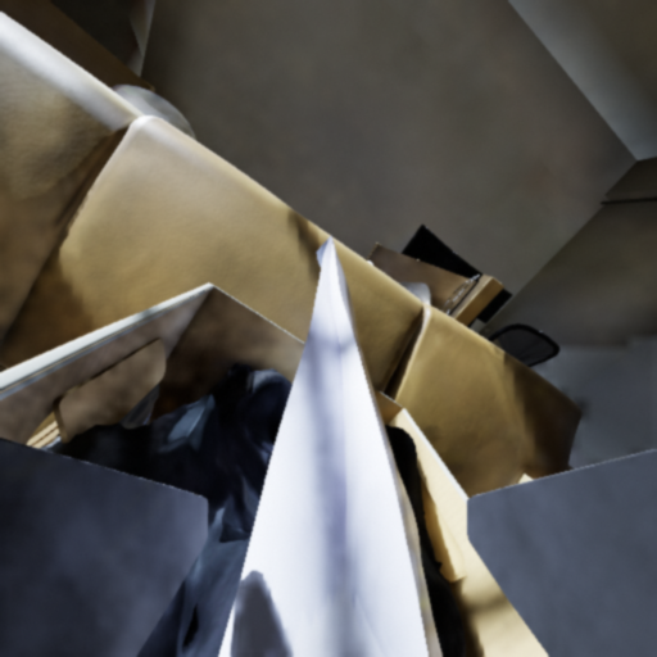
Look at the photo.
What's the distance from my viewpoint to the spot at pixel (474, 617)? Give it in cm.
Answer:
About 21.3 centimetres
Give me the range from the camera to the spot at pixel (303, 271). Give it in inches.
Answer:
About 15.0 inches
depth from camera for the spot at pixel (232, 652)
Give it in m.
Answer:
About 0.060 metres
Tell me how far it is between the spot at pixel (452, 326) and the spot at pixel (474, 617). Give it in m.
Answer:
About 0.406 metres
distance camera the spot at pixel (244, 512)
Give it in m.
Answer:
About 0.168 metres
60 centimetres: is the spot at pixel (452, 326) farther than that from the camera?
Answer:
No
